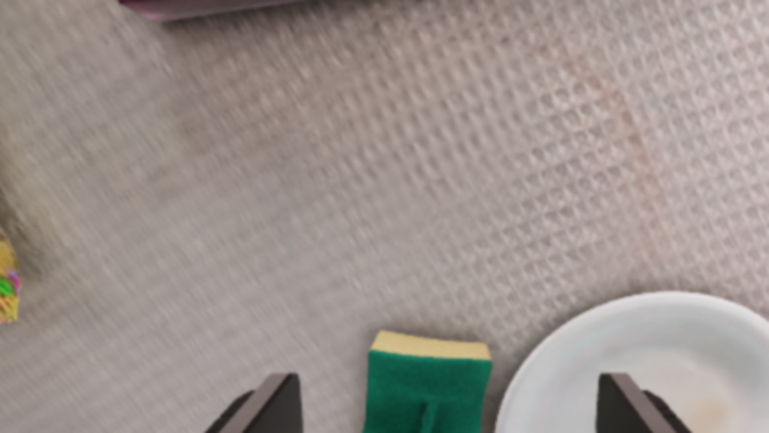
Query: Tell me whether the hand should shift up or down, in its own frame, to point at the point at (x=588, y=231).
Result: up
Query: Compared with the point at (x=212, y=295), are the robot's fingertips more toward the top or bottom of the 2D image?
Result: bottom
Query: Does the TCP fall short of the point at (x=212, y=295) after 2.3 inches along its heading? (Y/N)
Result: Y
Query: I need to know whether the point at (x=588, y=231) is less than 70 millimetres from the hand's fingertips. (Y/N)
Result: N
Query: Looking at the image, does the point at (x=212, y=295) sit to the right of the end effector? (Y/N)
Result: N
